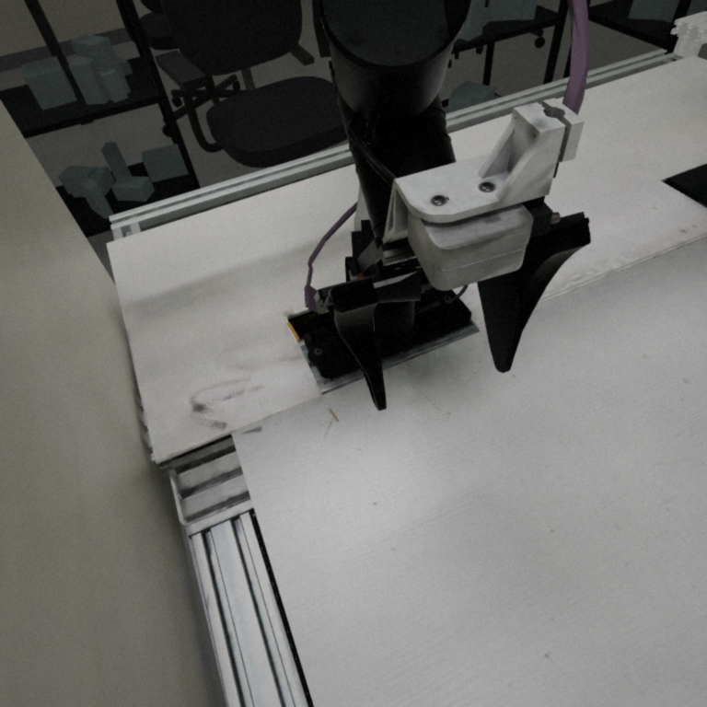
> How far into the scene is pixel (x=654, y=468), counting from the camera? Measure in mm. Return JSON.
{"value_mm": 466}
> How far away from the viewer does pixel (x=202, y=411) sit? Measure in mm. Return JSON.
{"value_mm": 543}
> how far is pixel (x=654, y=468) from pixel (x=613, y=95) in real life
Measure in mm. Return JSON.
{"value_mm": 792}
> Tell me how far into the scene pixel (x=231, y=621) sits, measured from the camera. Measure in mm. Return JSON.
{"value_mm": 434}
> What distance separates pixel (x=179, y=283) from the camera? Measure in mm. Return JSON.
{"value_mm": 686}
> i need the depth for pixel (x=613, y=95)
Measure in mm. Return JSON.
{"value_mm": 932}
